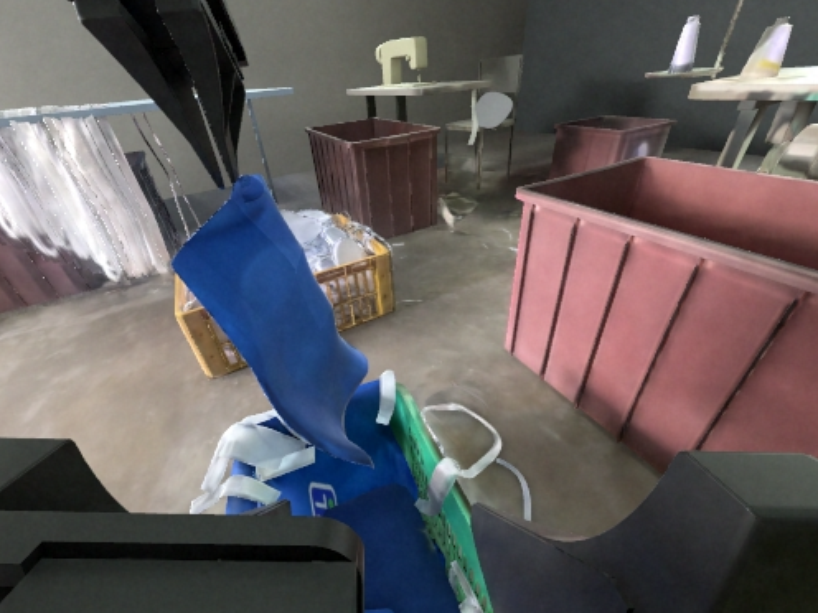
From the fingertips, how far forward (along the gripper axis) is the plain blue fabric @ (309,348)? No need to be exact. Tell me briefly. 9 inches or so.
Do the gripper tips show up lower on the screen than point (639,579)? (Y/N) N.
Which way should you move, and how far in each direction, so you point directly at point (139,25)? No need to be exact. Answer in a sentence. That's 6 inches left and 8 inches up.
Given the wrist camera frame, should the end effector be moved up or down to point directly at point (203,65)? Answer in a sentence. That's a move up.
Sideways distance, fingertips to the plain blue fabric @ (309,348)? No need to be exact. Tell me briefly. Close to 3 inches left.
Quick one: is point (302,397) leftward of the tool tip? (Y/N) Y
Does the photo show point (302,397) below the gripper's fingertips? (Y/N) N.
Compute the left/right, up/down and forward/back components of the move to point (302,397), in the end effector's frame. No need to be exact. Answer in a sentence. Move the gripper 3 inches left, 3 inches down and 7 inches forward.
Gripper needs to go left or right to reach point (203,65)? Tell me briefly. left
